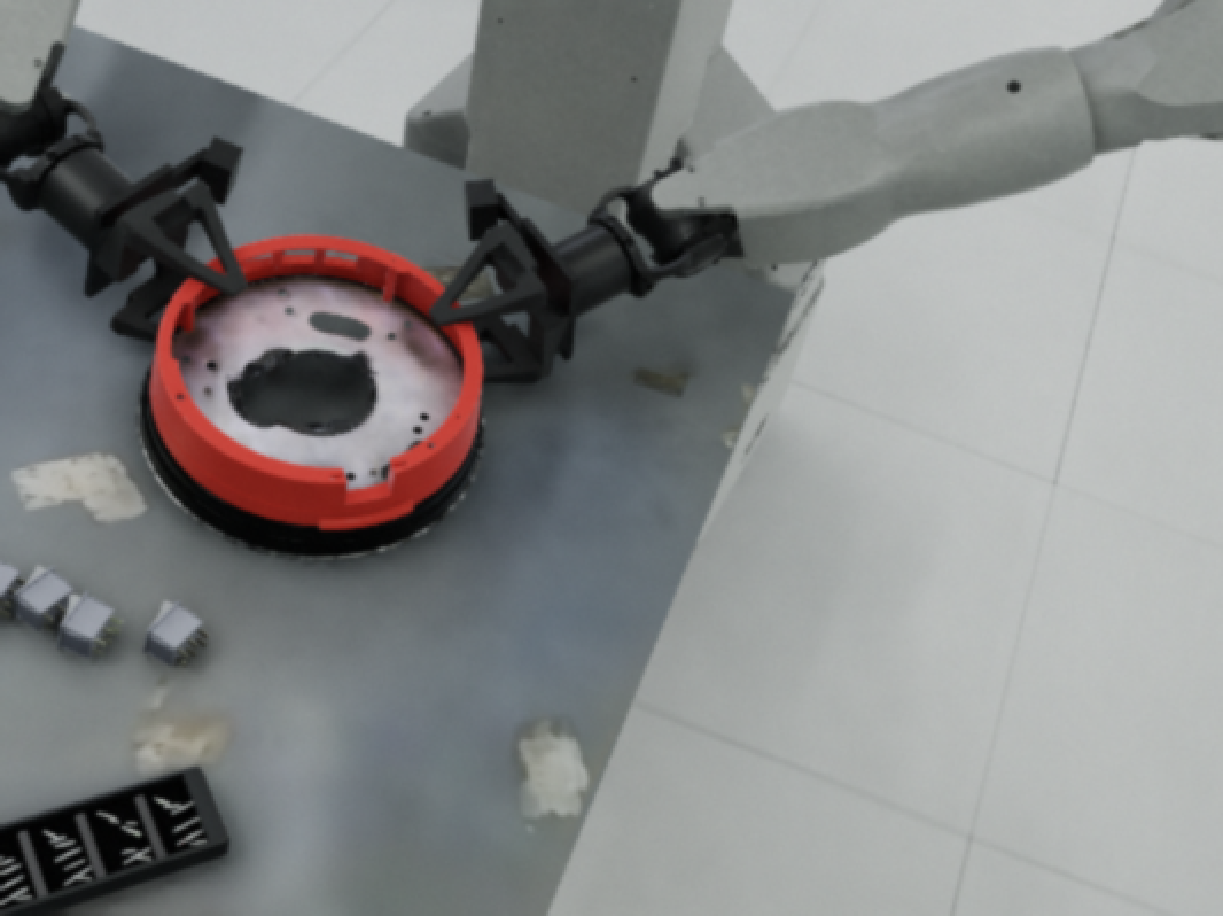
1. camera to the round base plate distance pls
Approximately 111.1 cm.
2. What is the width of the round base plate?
roughly 22.9 cm
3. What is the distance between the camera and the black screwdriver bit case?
Around 98.4 cm.
